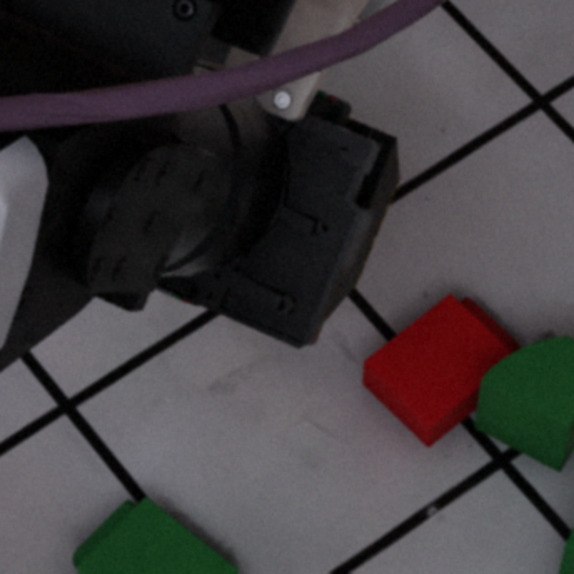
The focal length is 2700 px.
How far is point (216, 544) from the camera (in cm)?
84.8
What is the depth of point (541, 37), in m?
0.954
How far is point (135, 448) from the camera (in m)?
0.866
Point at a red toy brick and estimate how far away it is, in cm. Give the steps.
Pixel: (406, 367)
Edge pixels: (392, 413), (487, 315)
Size in pixels = √((487 − 392)² + (413 − 315)²) = 136 px
Real size ≈ 4.5 cm
Distance = focal length × real size ÷ size in pixels = 2700 × 4.5 ÷ 136 = 89.3 cm
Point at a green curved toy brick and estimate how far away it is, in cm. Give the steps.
Pixel: (563, 396)
Edge pixels: (512, 448), (570, 337)
Size in pixels = √((570 − 512)² + (448 − 337)²) = 125 px
Real size ≈ 4.2 cm
Distance = focal length × real size ÷ size in pixels = 2700 × 4.2 ÷ 125 = 90.7 cm
